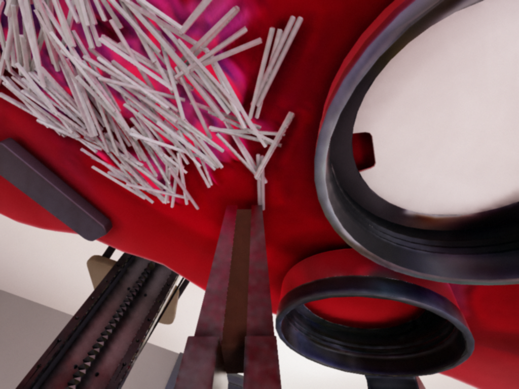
Along the gripper's axis, how far is the small dark grey block ahead of the jaws (cm)? Round it.
2 cm.
Along the gripper's axis, how far is point (134, 143) ahead of the jaws (cm)? Round it.
1 cm.
Please say if the small dark grey block is on the left or right of the tool.
Left.
Follow the gripper's pointing line: does it get within 1.9 cm of point (208, 96)?
No.
is the gripper right of point (175, 29)
Yes.
